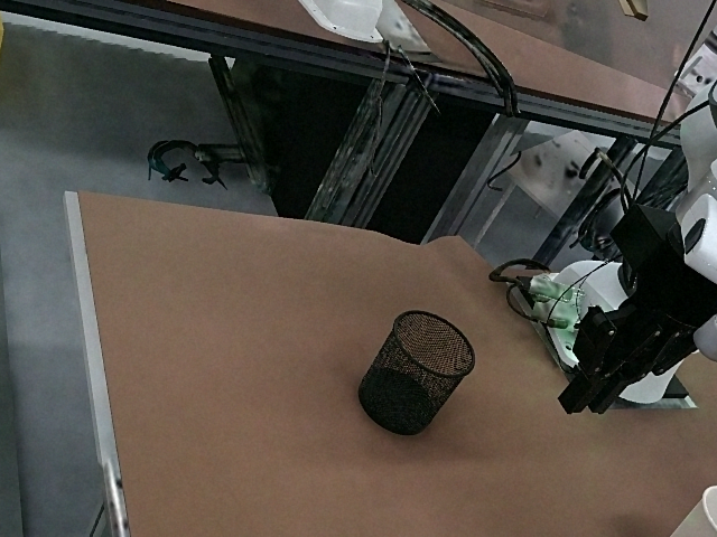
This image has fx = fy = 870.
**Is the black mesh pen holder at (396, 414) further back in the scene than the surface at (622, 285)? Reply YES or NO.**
NO

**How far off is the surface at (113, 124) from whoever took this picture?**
The surface at (113, 124) sits about 2.450 meters away.

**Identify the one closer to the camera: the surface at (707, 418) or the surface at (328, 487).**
The surface at (328, 487) is the nearer one.

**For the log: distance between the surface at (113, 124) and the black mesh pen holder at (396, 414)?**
roughly 1.805 meters

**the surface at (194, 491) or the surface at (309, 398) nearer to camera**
The closer one is the surface at (194, 491).

